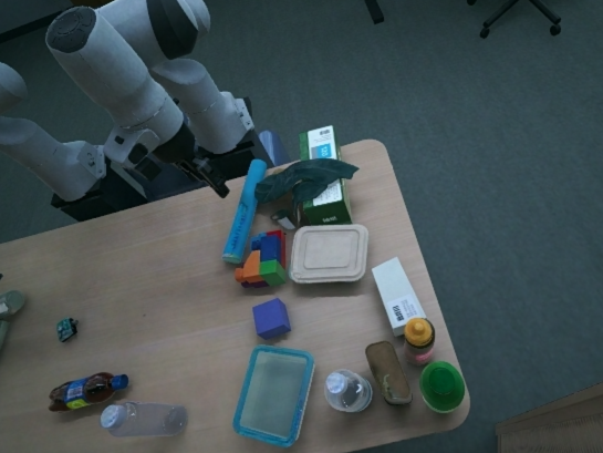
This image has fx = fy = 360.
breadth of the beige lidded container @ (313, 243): 0.164 m
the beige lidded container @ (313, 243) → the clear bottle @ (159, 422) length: 0.433 m
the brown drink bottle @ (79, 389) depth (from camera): 0.742 m
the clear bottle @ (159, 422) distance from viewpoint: 0.639 m
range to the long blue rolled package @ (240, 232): 0.868 m
